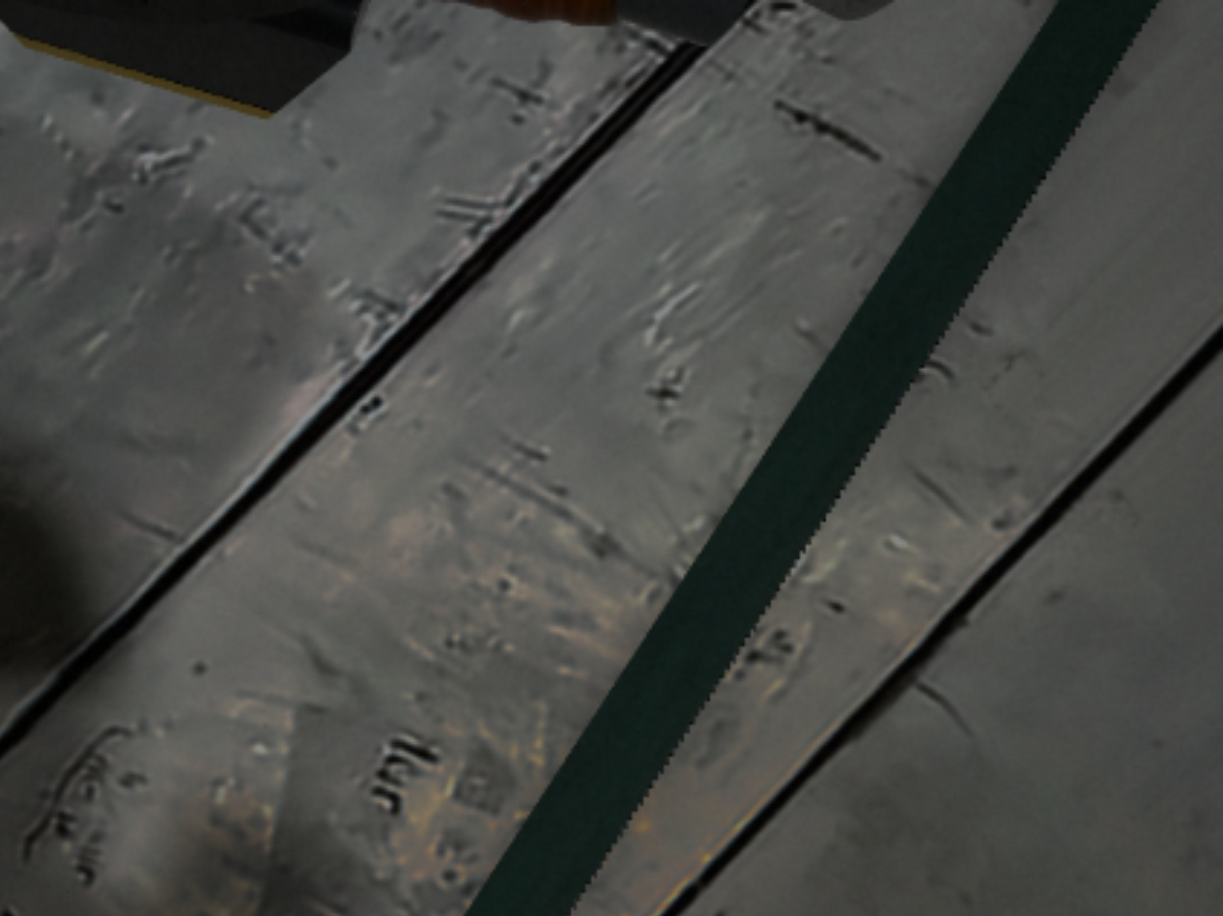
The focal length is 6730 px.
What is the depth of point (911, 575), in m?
0.96
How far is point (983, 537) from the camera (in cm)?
96.6
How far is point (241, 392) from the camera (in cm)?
97.9
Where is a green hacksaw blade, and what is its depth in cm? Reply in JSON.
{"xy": [978, 184], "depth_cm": 98.4}
